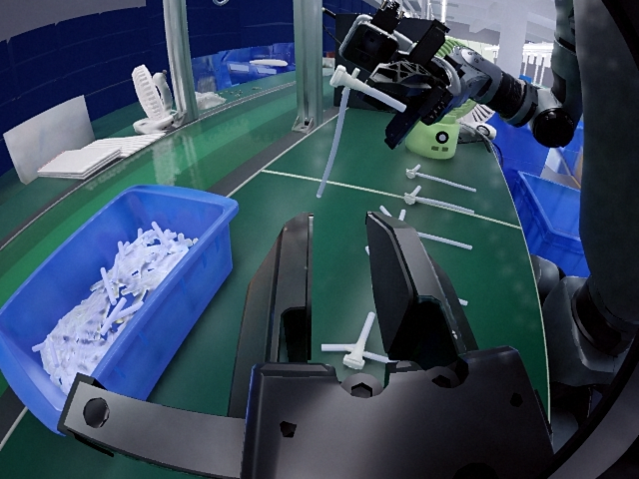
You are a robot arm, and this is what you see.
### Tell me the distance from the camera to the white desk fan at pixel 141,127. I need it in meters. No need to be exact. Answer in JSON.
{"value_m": 0.60}

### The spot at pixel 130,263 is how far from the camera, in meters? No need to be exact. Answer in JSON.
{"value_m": 0.21}

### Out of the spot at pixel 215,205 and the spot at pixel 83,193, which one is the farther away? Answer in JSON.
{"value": "spot at pixel 83,193"}

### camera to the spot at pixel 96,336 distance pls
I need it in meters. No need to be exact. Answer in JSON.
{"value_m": 0.17}

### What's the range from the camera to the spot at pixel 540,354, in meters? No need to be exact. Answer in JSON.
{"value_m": 0.16}

